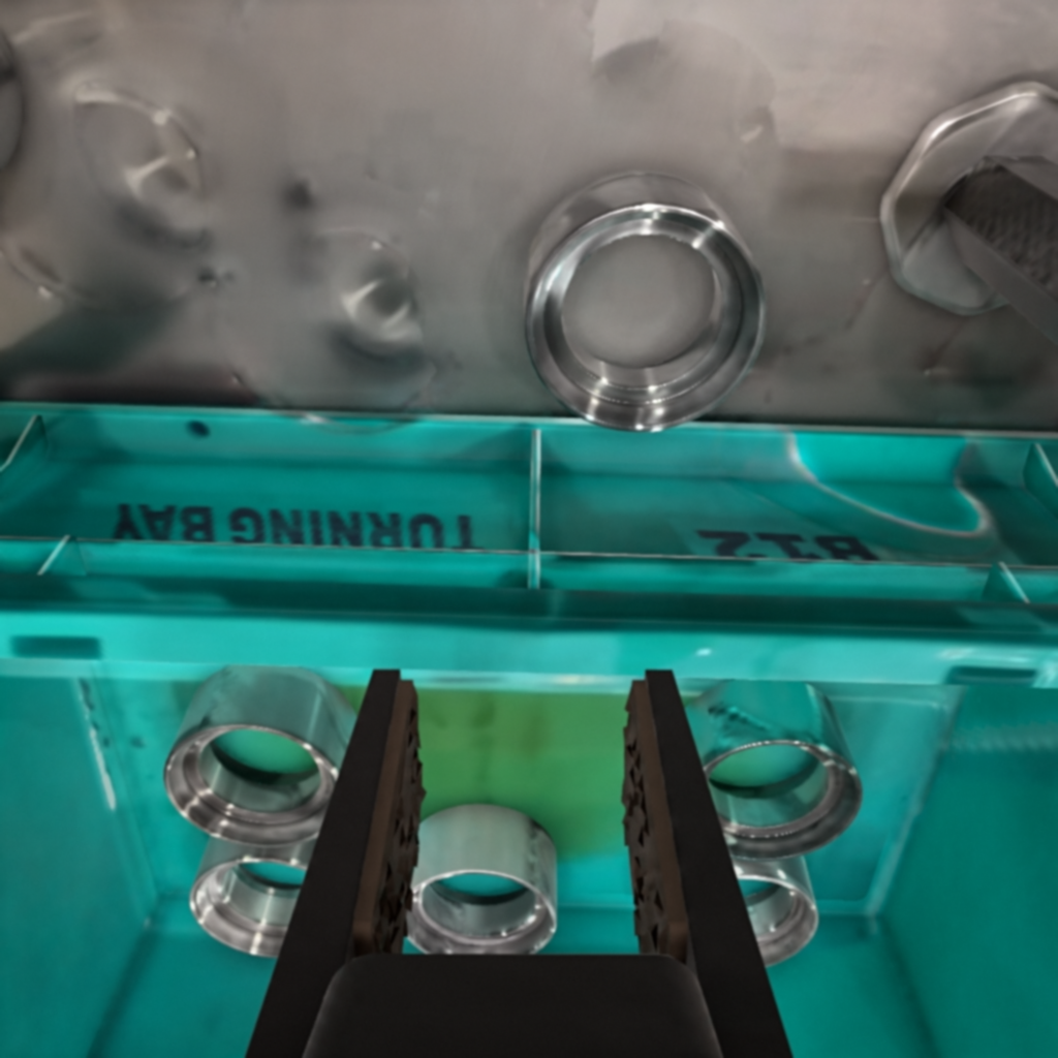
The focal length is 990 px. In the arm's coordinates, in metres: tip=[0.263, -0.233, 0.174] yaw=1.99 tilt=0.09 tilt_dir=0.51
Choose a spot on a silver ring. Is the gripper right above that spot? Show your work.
Silver ring: at (238, 697)
Going straight down, the gripper lands at: (520, 268)
Offset right in the picture: about -0.115 m
Offset up in the picture: about -0.165 m
Picture right, in the arm's axes = (cos(yaw), sin(yaw)) = (cos(1.99), sin(1.99)) = (-0.407, 0.913)
Picture up, in the arm's axes = (-sin(yaw), cos(yaw)) = (-0.913, -0.407)
Move = offset right * picture right + offset up * picture up = -0.115 * (-0.407, 0.913) + (-0.165) * (-0.913, -0.407) = (0.197, -0.038) m
Goal = tip + move = (0.263, -0.233) + (0.197, -0.038) = (0.460, -0.271) m
Distance to move = sqrt(0.197^2 + (-0.038)^2) = 0.201 m
Lined up (within 0.02 m)? 0.201 >= 0.02, so no
